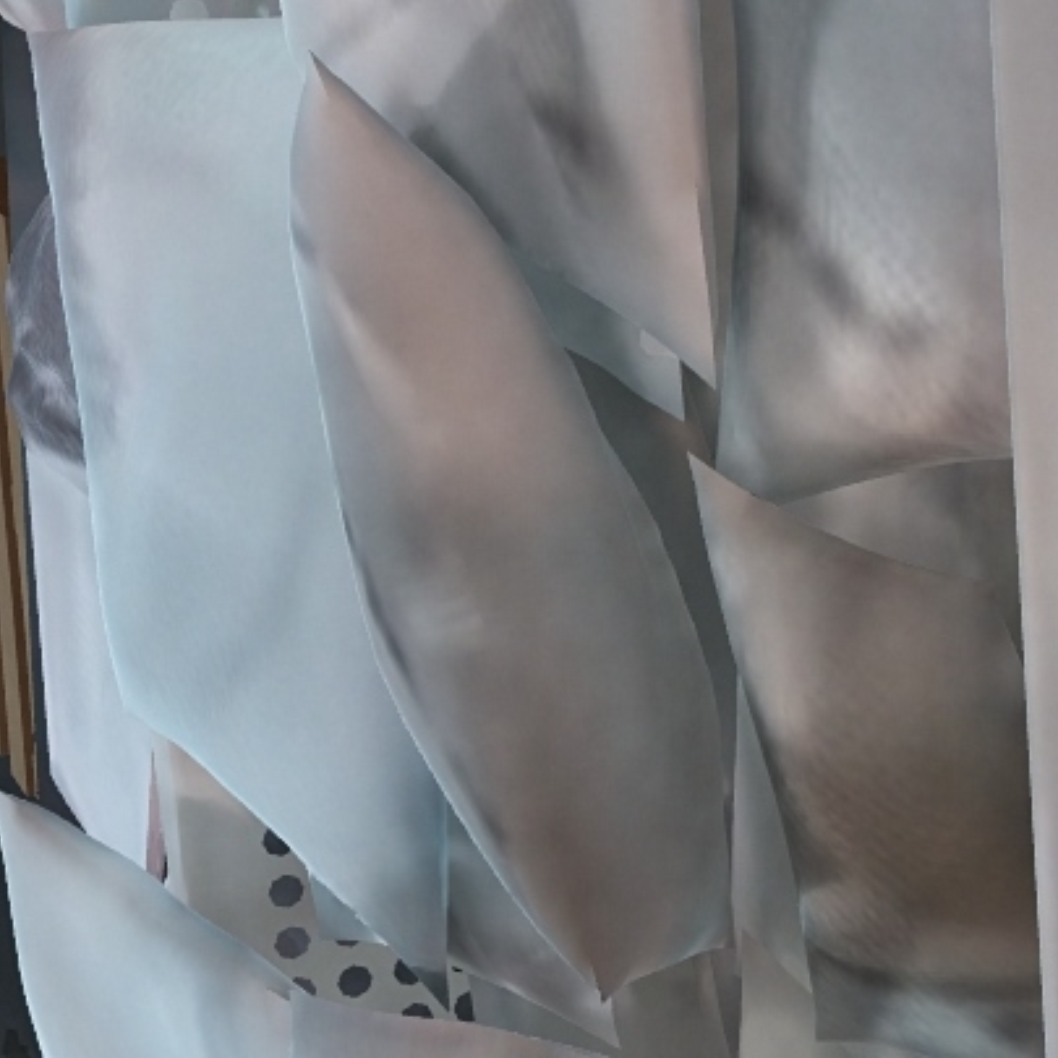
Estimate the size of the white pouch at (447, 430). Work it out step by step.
Real size ≈ 12.5 cm
Endpoints: (303, 85), (671, 963)
Size in pixels = √((671 - 303)² + (963 - 85)²) = 952 px
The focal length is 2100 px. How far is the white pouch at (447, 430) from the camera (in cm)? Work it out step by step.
Distance from the camera = focal length × real size / size in pixels = 2100 × 12.5 / 952 = 27.6 cm
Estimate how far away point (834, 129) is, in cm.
25.1
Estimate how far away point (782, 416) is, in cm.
26.8
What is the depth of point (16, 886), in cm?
40.4
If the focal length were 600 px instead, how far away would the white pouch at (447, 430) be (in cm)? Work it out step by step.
Distance from the camera = focal length × real size / size in pixels = 600 × 12.5 / 952 = 7.9 cm
